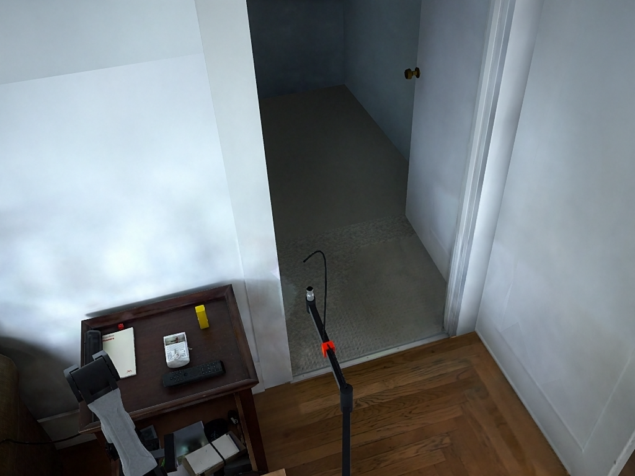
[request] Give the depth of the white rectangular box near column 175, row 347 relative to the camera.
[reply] Estimated at 1.72 m.
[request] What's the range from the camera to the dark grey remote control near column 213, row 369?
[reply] Around 1.67 m.
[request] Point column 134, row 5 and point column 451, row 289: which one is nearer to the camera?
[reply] Point column 134, row 5 is the nearer one.
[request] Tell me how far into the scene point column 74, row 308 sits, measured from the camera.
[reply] Looks like 1.84 m.
